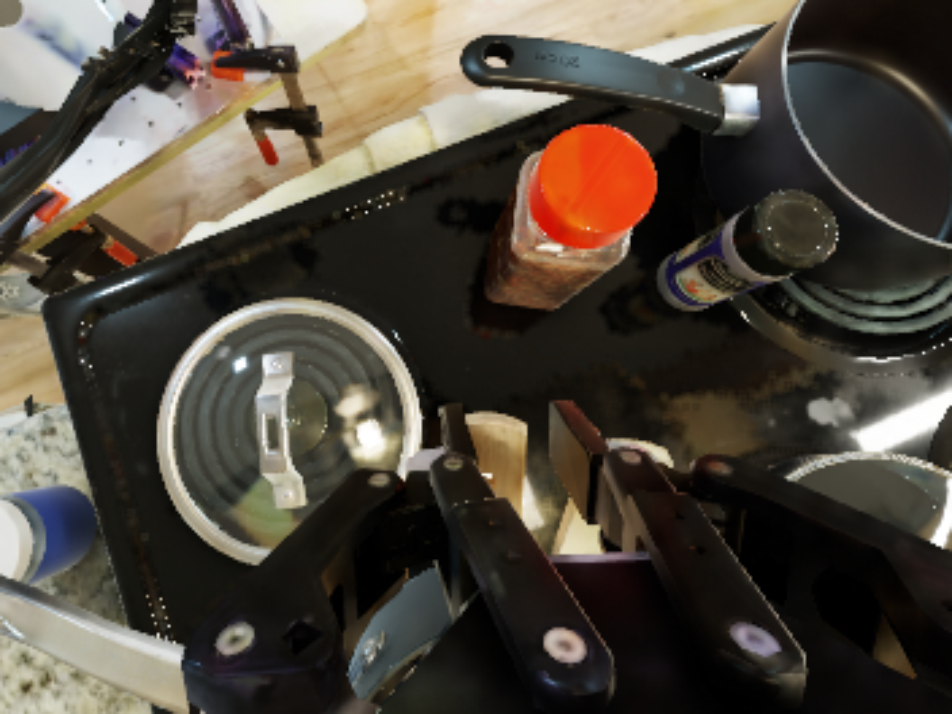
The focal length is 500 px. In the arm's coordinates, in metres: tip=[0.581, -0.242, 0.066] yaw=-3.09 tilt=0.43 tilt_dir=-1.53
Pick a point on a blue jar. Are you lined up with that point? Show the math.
Blue jar: at (44, 507)
Where the gripper would land: (499, 430)
Gap right in the picture ≈ -0.286 m
Gap up in the picture ≈ -0.044 m
Picture right, in the arm's axes = (cos(yaw), sin(yaw)) = (cos(-3.09), sin(-3.09)) = (-0.999, -0.052)
Picture up, in the arm's axes = (-sin(yaw), cos(yaw)) = (0.052, -0.999)
Move = gap right · picture right + gap up · picture up = -0.286 · (-0.999, -0.052) + (-0.044) · (0.052, -0.999) = (0.283, 0.059) m
Goal = tip + move = (0.581, -0.242) + (0.283, 0.059) = (0.864, -0.183) m
Length of the move = √(0.283² + 0.059²) = 0.289 m
Lined up (within 0.02 m)? 0.289 ≥ 0.02, so no
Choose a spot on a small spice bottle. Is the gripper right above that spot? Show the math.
Small spice bottle: at (693, 279)
Where the gripper would land: (499, 430)
Gap right in the picture ≈ 0.161 m
Gap up in the picture ≈ 0.089 m
Picture right, in the arm's axes = (cos(yaw), sin(yaw)) = (cos(-3.09), sin(-3.09)) = (-0.999, -0.052)
Picture up, in the arm's axes = (-sin(yaw), cos(yaw)) = (0.052, -0.999)
Move = gap right · picture right + gap up · picture up = 0.161 · (-0.999, -0.052) + 0.089 · (0.052, -0.999) = (-0.156, -0.097) m
Goal = tip + move = (0.581, -0.242) + (-0.156, -0.097) = (0.425, -0.339) m
Length of the move = √((-0.156)² + (-0.097)²) = 0.184 m
Lined up (within 0.02 m)? 0.184 ≥ 0.02, so no
